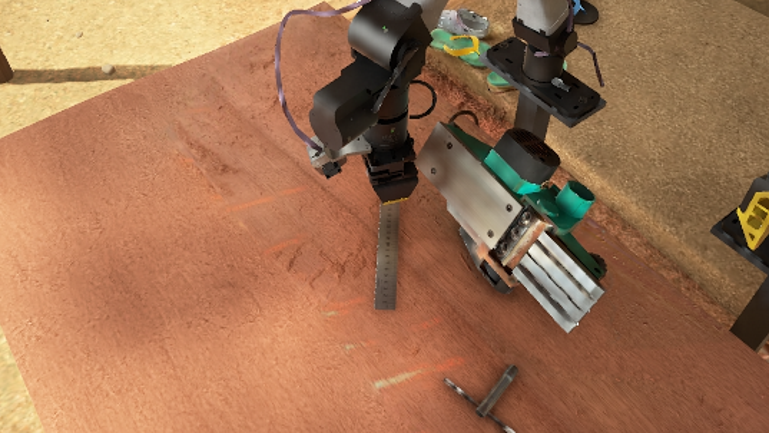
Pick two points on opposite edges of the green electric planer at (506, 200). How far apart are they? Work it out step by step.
Actual size ≈ 30.2 cm
Endpoints: (436, 124), (599, 300)
Apparent size = √((599 - 436)² + (300 - 124)²) = 240 px
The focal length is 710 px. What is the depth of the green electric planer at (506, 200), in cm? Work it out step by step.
Depth = focal length · actual size / apparent size = 710 · 30.2 / 240 = 89.3 cm
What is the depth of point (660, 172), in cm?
182.1
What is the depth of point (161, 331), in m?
0.882
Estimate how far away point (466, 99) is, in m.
2.179
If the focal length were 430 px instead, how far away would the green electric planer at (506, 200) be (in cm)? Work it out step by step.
Depth = focal length · actual size / apparent size = 430 · 30.2 / 240 = 54.1 cm
